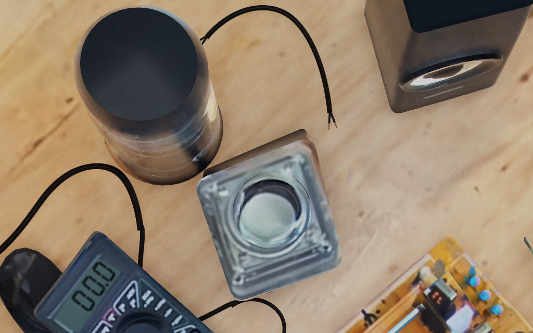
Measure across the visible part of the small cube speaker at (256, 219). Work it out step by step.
Physical span ≈ 7.2 cm
Edges: (211, 235), (327, 196)
Apparent span = sqrt((327 - 211)^2 + (235 - 196)^2) = 122 px
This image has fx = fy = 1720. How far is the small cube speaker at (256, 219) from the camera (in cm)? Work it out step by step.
Distance from the camera = focal length * physical span / apparent span = 1720 * 7.2 / 122 = 101.5 cm
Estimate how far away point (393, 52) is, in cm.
100.7
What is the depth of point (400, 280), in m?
1.07
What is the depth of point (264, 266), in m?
1.01
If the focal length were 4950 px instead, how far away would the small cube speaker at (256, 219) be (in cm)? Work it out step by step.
Distance from the camera = focal length * physical span / apparent span = 4950 * 7.2 / 122 = 292.1 cm
